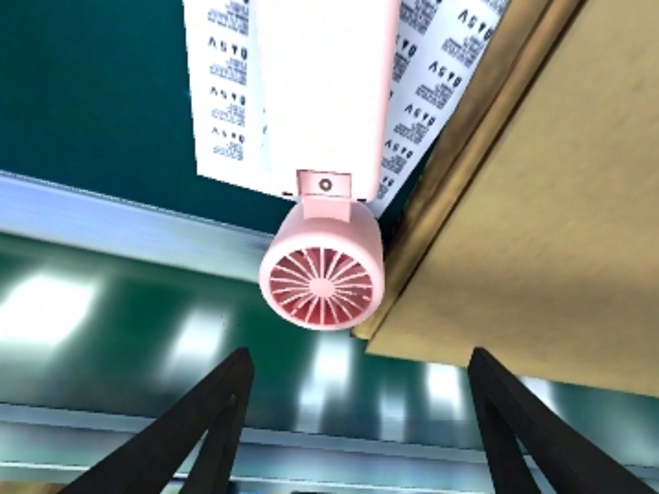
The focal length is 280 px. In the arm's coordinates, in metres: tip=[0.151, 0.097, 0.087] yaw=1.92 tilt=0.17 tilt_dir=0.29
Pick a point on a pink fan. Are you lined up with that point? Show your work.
Pink fan: pixel (332, 117)
Where the gripper would land: (363, 261)
Gap right in the image ≈ -0.011 m
Gap up in the image ≈ 0.066 m
Image right, in the arm's axes = (cos(yaw), sin(yaw)) = (cos(1.92), sin(1.92)) = (-0.342, 0.940)
Image up, in the arm's axes = (-sin(yaw), cos(yaw)) = (-0.940, -0.342)
Move = gap right × image right + gap up × image up = -0.011 × (-0.342, 0.940) + 0.066 × (-0.940, -0.342) = (-0.058, -0.033) m
Goal = tip + move = (0.151, 0.097) + (-0.058, -0.033) = (0.093, 0.064) m
Length of the move = √((-0.058)² + (-0.033)²) = 0.067 m
Lined up (within 0.02 m)? 0.067 ≥ 0.02, so no
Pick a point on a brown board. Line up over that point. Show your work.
Brown board: pixel (396, 275)
Where the gripper would land: (363, 261)
Gap right in the image ≈ 0.022 m
Gap up in the image ≈ -0.037 m
Image right, in the arm's axes = (cos(yaw), sin(yaw)) = (cos(1.92), sin(1.92)) = (-0.342, 0.940)
Image up, in the arm's axes = (-sin(yaw), cos(yaw)) = (-0.940, -0.342)
Move = gap right × image right + gap up × image up = 0.022 × (-0.342, 0.940) + (-0.037) × (-0.940, -0.342) = (0.027, 0.033) m
Goal = tip + move = (0.151, 0.097) + (0.027, 0.033) = (0.178, 0.130) m
Length of the move = √(0.027² + 0.033²) = 0.043 m
Lined up to begin with (within 0.02 m)? 0.043 ≥ 0.02, so no
